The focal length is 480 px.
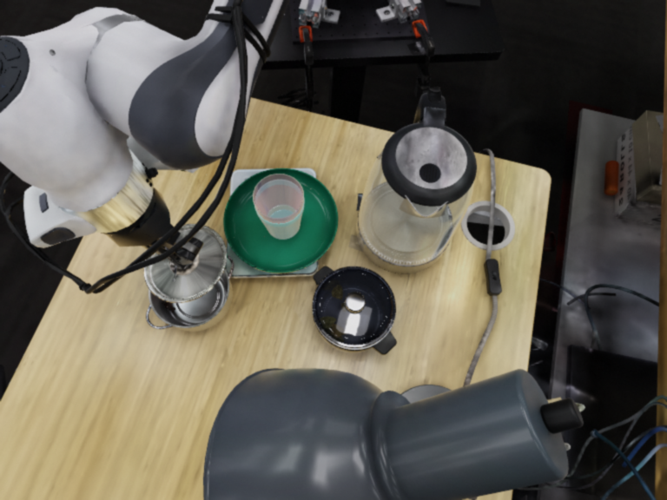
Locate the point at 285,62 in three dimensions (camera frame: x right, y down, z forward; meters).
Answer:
(-0.104, -0.405, 1.030)

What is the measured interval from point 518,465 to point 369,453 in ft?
0.24

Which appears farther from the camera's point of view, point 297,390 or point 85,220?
point 85,220

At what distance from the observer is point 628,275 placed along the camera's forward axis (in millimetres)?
1579

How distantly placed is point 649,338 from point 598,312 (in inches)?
6.54

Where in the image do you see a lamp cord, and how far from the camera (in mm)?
(489, 262), 782 mm

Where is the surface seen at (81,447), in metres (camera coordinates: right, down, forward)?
(-0.363, 0.284, 0.684)

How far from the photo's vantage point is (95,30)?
387mm

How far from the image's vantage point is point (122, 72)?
14.66 inches

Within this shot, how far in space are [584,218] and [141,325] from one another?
1.50m

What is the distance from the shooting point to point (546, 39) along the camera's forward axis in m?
2.02

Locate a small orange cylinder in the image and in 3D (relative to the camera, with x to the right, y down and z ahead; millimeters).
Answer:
(611, 167), at (983, -293, 1679)

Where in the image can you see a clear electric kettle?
(406, 210)

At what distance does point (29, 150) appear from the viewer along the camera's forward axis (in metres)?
0.36

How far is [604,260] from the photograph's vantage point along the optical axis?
1595 millimetres

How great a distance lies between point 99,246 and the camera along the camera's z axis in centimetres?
79.3

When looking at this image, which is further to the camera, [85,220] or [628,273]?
[628,273]

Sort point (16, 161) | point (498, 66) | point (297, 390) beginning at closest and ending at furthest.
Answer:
point (297, 390), point (16, 161), point (498, 66)

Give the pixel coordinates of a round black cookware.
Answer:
[366, 300]

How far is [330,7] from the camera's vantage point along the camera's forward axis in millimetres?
1068

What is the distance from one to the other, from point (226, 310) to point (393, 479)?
52.9cm

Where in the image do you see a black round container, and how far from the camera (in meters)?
(386, 340), 0.696 meters
